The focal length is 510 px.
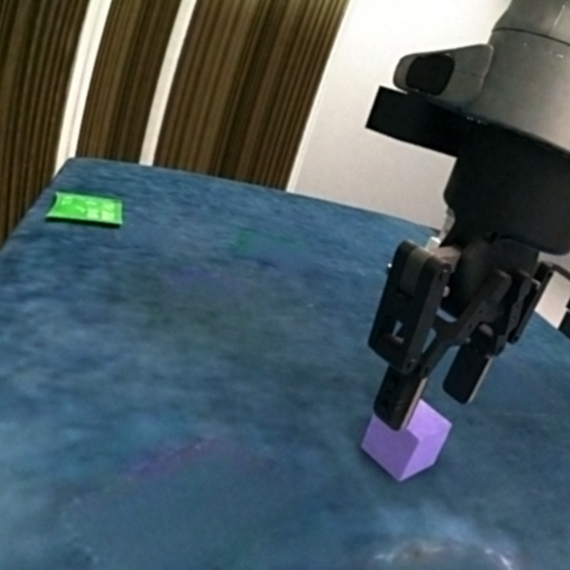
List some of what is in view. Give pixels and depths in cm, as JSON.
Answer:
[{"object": "green packet", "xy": [78, 209], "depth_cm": 57.8}]

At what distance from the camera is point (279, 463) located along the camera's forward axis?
0.922 feet

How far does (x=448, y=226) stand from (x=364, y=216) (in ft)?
1.135

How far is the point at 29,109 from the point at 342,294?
0.688 meters

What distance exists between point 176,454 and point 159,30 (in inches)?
47.61

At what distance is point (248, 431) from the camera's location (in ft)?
0.990

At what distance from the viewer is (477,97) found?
221 millimetres

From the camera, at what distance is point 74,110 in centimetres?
93.7

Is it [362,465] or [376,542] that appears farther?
[362,465]

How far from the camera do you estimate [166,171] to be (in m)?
0.879

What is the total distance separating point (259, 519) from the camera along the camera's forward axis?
0.238m

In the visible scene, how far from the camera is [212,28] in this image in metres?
1.309

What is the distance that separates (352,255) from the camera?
2.300 feet

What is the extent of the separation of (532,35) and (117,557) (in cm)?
29.4

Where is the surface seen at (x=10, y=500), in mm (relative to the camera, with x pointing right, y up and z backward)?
(-135, -95, -206)

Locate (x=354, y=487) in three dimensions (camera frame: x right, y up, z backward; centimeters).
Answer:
(3.8, -11.6, -27.5)

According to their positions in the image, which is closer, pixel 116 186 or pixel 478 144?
pixel 478 144

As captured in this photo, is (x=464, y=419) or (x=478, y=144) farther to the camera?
(x=464, y=419)
